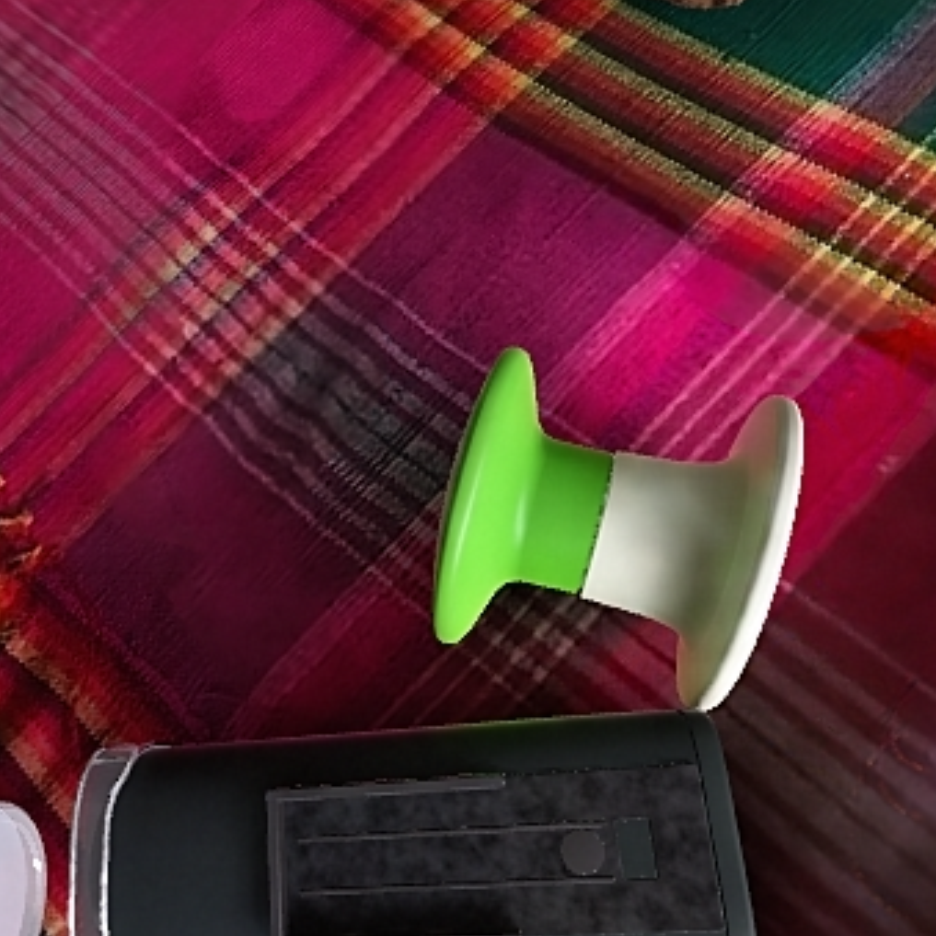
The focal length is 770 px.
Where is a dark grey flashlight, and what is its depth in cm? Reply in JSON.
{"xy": [202, 865], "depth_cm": 8.0}
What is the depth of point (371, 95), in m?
0.131
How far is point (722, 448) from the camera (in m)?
0.105
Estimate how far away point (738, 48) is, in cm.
12.3
